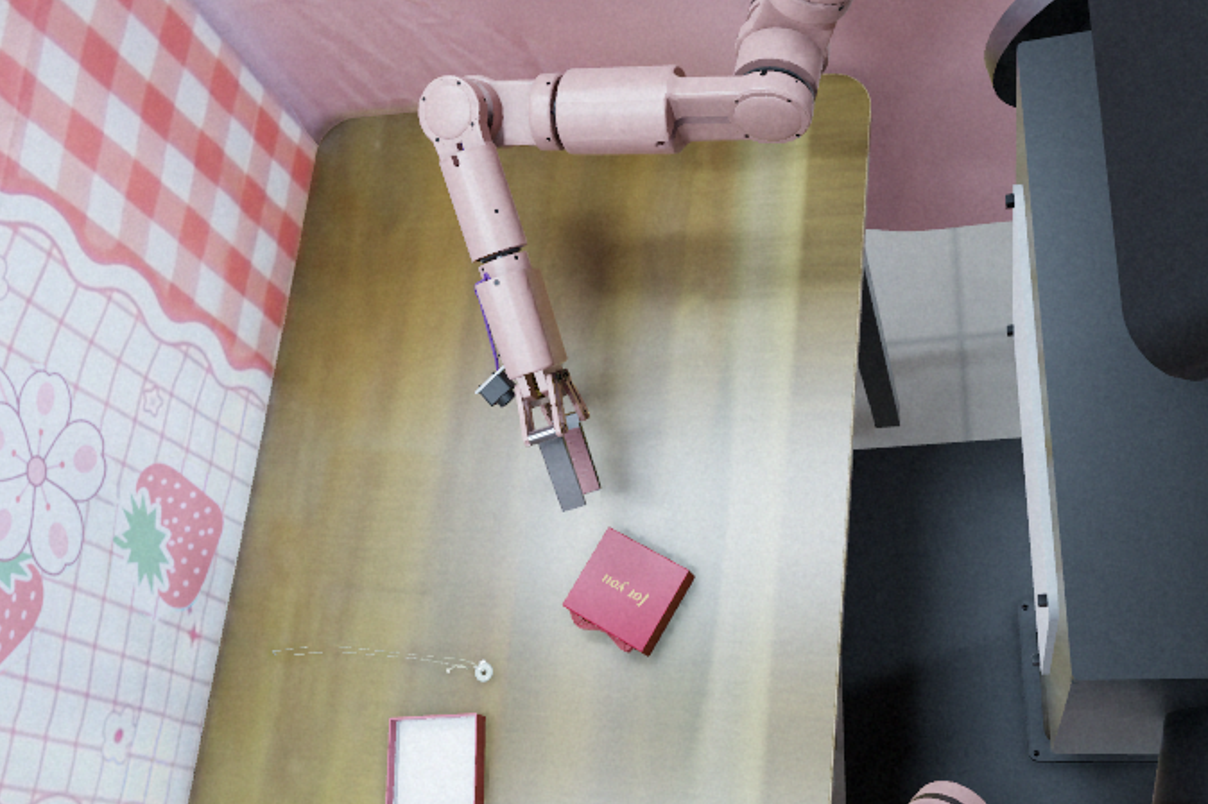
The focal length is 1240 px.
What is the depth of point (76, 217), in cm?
99.7
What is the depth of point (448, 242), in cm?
128.0
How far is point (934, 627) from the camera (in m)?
1.411
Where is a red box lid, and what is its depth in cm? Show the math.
Position in the image: (635, 598)
Endpoints: (582, 569), (670, 619)
Apparent size = sqrt((670 - 582)^2 + (619 - 569)^2) = 101 px
Real size ≈ 8.9 cm
Depth = focal length * real size / apparent size = 1240 * 8.9 / 101 = 109.3 cm
